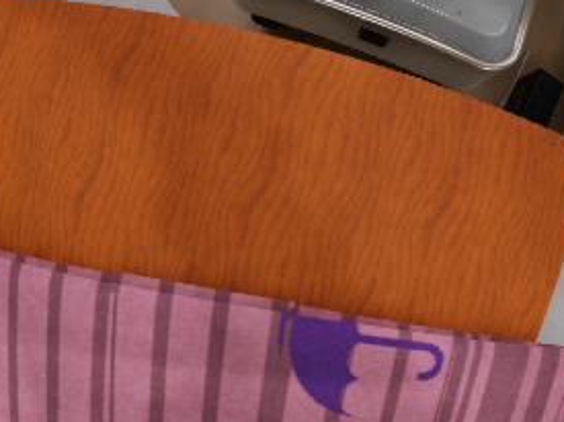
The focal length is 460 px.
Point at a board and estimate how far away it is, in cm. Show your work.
Location: (485, 209)
Edge pixels: (225, 290), (276, 37)
Size in the image = √((276 - 225)² + (290 - 37)²) = 258 px
Actual size ≈ 11.7 cm
Depth = focal length · actual size / size in the image = 460 · 11.7 / 258 = 20.9 cm
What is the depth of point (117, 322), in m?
0.199
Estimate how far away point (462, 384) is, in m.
0.199
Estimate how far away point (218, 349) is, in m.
0.199
